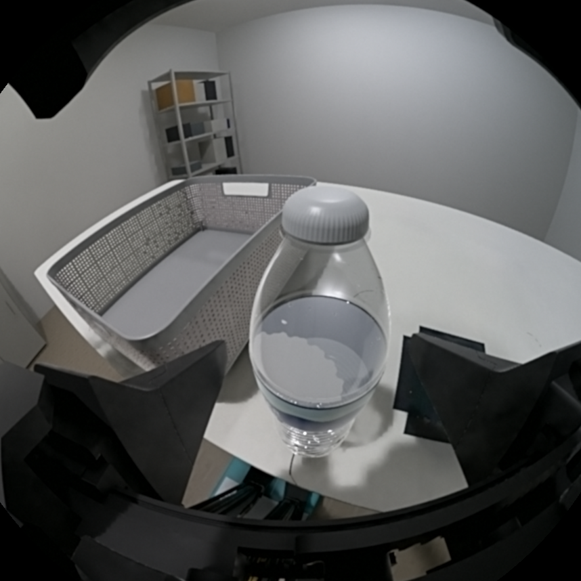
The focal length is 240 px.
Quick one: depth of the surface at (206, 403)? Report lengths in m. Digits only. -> 0.081
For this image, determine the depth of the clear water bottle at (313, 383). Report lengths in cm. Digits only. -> 7.9
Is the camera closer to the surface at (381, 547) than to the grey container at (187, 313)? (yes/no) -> Yes
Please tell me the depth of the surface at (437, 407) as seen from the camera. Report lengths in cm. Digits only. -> 7.8
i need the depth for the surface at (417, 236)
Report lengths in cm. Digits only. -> 46.0
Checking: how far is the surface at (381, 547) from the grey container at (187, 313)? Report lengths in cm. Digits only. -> 16.1
